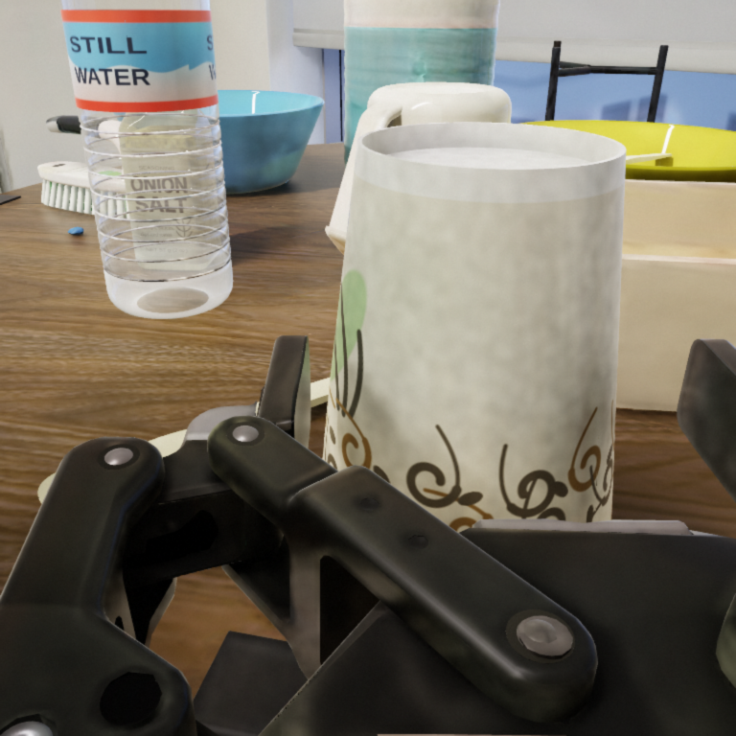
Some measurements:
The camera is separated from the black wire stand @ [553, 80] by fifty-eight centimetres.
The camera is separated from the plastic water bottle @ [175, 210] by thirty-three centimetres.
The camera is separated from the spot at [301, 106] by sixty-six centimetres.
